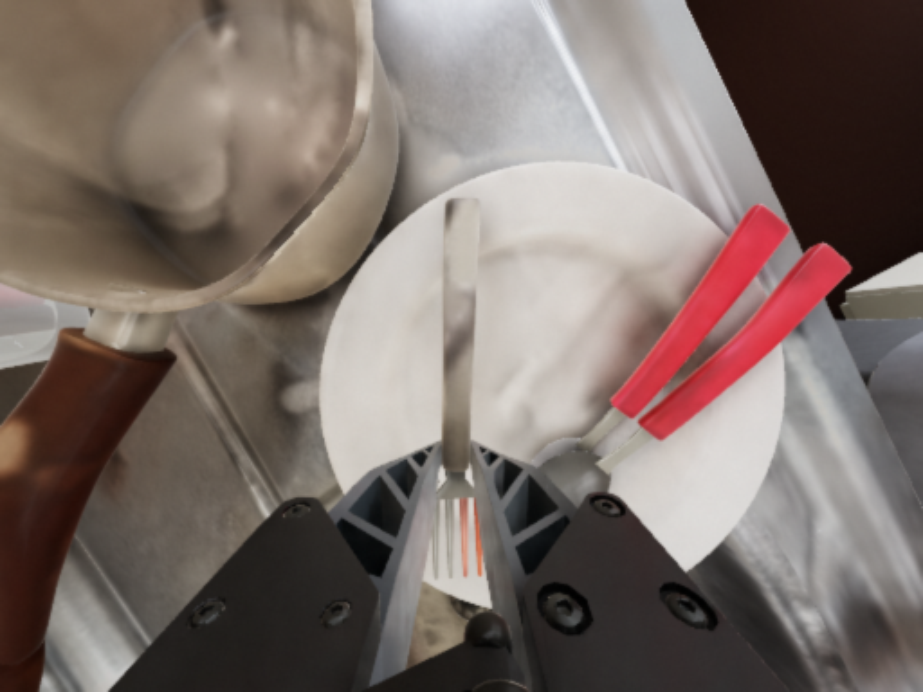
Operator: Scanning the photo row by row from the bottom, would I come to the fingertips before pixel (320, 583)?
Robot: no
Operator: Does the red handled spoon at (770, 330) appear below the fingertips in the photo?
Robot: no
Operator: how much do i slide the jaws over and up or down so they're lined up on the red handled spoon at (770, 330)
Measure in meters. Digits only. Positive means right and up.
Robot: 0.141, 0.046
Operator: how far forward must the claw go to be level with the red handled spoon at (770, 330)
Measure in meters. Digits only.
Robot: 0.017
